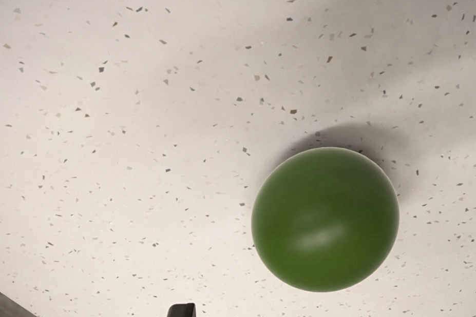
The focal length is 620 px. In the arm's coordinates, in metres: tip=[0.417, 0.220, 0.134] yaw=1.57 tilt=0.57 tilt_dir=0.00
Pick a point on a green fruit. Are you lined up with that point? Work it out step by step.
Green fruit: at (314, 241)
Spot straight below the gripper: (319, 75)
Offset right in the image ≈ -0.005 m
Offset up in the image ≈ -0.038 m
Image right, in the arm's axes = (cos(yaw), sin(yaw)) = (cos(1.57), sin(1.57)) = (0.001, 1.000)
Image up, in the arm's axes = (-sin(yaw), cos(yaw)) = (-1.000, 0.001)
Move = offset right · image right + offset up · image up = -0.005 · (0.001, 1.000) + (-0.038) · (-1.000, 0.001) = (0.038, -0.005) m
Target = tip + move = (0.417, 0.220) + (0.038, -0.005) = (0.455, 0.215) m
Distance to move = √(0.038² + (-0.005)²) = 0.038 m
Lined up (within 0.02 m)? 0.038 ≥ 0.02, so no
